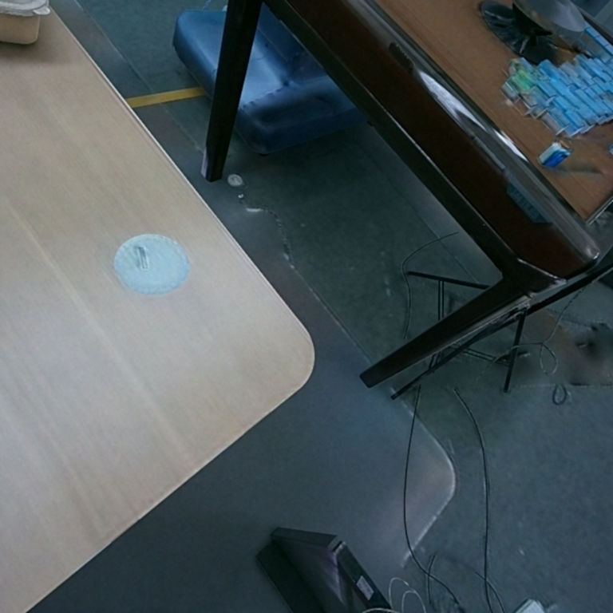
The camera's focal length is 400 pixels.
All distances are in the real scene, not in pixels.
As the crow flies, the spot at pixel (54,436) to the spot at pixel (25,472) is 3.0 centimetres.
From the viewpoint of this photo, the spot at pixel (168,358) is 38.1 centimetres away.
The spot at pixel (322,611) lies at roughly 95.7 centimetres from the camera.
